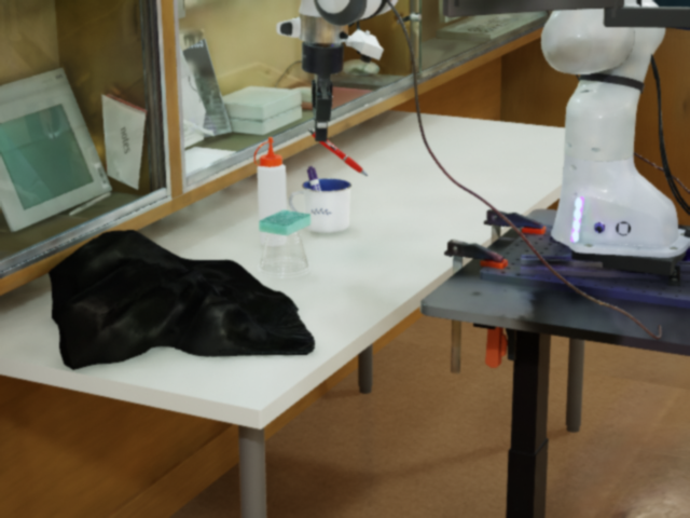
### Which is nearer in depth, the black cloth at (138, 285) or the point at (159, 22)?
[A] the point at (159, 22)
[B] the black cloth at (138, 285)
B

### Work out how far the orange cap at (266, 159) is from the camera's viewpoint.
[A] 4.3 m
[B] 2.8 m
B

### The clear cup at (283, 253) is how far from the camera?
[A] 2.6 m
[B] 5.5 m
A

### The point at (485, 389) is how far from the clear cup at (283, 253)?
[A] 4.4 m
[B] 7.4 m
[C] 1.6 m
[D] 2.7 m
C

